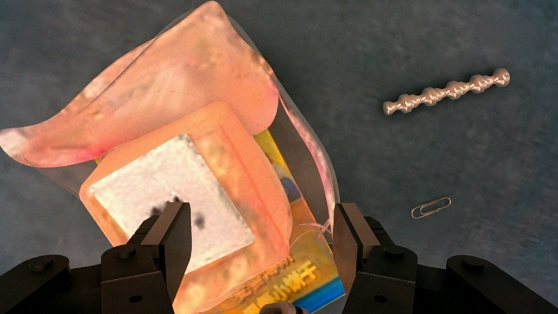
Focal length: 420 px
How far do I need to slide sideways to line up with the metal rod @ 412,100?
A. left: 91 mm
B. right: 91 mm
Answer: B.
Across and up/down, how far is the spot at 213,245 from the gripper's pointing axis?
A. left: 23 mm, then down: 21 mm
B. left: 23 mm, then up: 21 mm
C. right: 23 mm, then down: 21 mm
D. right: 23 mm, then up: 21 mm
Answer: A.
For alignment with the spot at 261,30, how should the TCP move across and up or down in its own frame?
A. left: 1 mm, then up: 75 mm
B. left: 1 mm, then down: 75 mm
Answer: A.
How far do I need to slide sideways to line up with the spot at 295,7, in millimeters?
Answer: Right: 19 mm
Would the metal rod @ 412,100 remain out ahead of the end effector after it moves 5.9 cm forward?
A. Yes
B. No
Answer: A.
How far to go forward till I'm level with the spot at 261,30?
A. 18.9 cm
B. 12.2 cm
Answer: B.
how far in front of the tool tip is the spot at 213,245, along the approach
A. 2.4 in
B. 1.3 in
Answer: B.
